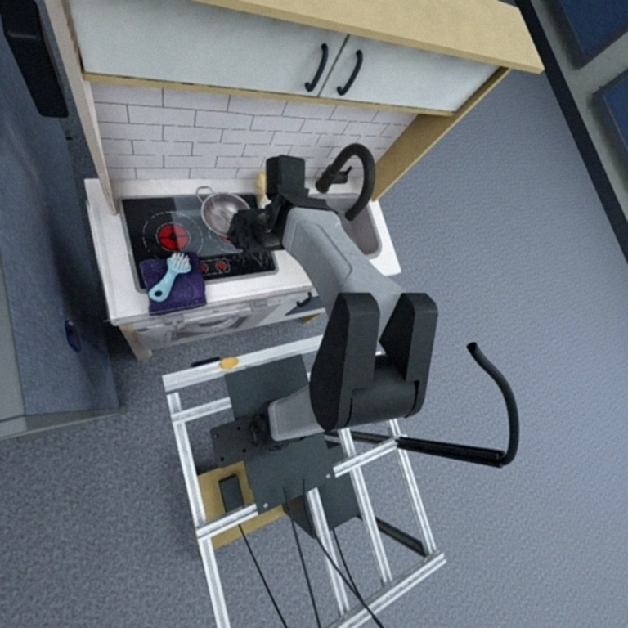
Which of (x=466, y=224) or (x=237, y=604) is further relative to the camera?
(x=466, y=224)

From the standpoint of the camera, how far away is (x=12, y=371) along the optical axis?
362 millimetres

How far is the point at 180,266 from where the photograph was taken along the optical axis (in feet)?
2.018

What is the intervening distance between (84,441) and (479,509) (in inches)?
65.01

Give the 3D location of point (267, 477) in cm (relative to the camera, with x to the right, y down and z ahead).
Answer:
(-8.5, 30.0, 61.5)

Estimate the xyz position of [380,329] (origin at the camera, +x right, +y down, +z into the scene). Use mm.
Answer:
(63, 15, 318)

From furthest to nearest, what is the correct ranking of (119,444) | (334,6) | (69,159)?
(69,159) → (119,444) → (334,6)

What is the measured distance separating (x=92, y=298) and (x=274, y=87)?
2.914 ft

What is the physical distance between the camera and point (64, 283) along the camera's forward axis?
688mm

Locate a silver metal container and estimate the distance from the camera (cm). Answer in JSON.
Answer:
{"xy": [216, 210], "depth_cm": 68.0}

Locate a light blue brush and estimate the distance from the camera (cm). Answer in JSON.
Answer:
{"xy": [174, 268], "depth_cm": 60.7}

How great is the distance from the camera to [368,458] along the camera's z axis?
2.318ft

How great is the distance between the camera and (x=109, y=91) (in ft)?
1.525

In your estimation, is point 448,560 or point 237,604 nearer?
point 237,604

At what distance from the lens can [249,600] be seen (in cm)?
111.0

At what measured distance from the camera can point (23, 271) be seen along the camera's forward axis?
0.458 meters

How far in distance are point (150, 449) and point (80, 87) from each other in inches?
41.29

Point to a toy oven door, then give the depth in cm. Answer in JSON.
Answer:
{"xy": [189, 334], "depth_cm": 91.5}

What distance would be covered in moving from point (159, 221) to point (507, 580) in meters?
2.022

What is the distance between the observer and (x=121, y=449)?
3.516ft
